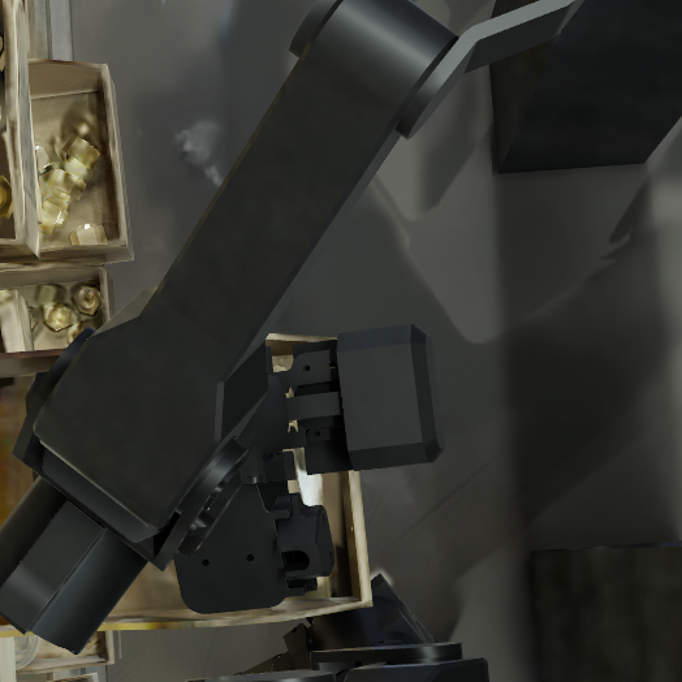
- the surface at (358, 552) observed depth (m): 1.02
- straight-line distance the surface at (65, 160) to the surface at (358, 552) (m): 0.55
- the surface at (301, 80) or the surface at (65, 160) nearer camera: surface at (301, 80)
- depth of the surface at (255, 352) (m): 0.78
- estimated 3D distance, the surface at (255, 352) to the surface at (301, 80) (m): 0.13
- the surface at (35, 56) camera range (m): 1.48
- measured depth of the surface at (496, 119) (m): 2.03
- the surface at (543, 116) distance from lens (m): 1.79
